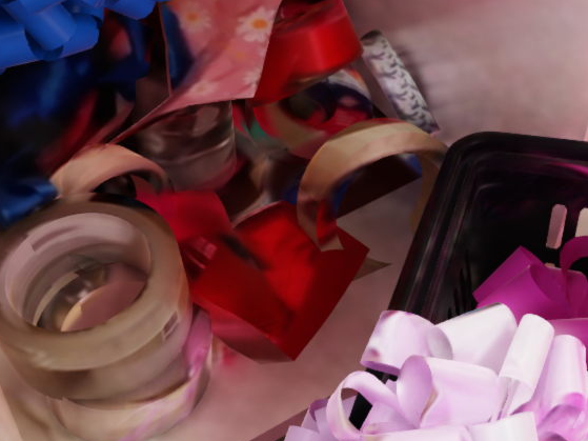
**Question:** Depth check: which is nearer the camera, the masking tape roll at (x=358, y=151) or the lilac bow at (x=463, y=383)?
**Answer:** the lilac bow

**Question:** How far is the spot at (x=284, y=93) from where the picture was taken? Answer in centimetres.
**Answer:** 54.6 centimeters

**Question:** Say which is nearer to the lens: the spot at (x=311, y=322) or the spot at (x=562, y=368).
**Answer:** the spot at (x=562, y=368)

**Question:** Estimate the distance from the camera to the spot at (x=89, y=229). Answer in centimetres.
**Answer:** 47.8 centimeters

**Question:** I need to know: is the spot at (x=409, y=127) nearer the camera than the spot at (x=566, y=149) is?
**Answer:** nope

